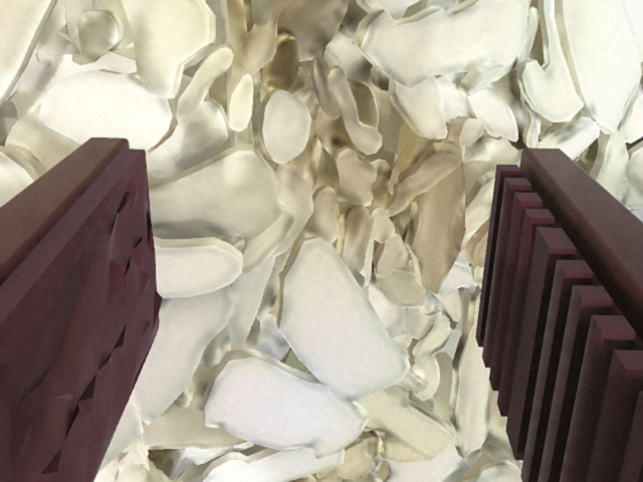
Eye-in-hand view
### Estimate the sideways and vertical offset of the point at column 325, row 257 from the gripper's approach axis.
Move 0.1 cm left and 3.4 cm down.

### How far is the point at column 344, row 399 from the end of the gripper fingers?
That's about 9.0 cm.

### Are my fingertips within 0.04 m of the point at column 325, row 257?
nope

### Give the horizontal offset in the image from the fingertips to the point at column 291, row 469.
Roughly 1.0 cm left.

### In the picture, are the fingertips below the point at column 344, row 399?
Nope.

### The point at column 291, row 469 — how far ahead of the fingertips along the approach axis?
9.0 cm forward.

